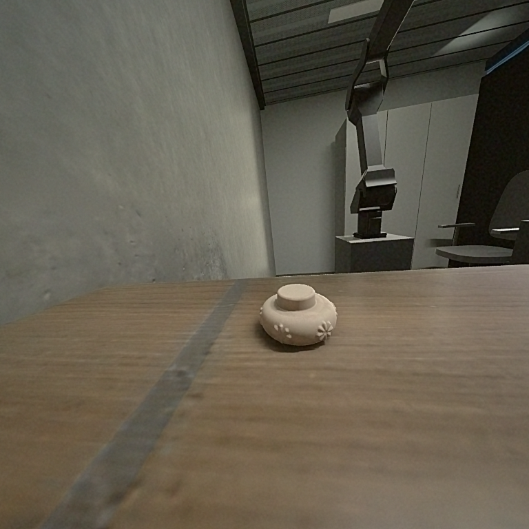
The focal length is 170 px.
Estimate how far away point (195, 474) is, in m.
0.054
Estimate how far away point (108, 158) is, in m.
0.293
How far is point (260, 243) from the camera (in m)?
1.686
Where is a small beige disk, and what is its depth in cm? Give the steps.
Position in the image: (290, 313)
Edge pixels: (270, 296), (326, 337)
Span in the image = √((326 − 270)² + (337 − 296)²) = 69 px
Actual span ≈ 4.7 cm
Distance = focal length × actual span / span in the image = 170 × 4.7 / 69 = 11.6 cm
